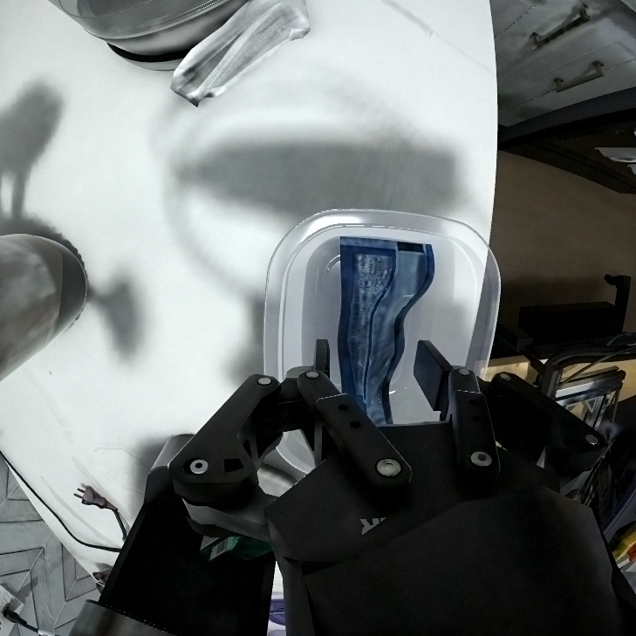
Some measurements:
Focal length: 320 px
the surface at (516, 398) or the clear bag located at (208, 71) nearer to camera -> The surface at (516, 398)
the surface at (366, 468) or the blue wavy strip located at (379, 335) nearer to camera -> The surface at (366, 468)
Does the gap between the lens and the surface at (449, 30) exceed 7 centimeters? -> Yes
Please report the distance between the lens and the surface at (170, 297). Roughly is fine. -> 21 centimeters
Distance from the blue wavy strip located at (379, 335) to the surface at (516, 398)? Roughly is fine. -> 9 centimeters
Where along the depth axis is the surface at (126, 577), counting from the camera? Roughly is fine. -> 17 centimeters
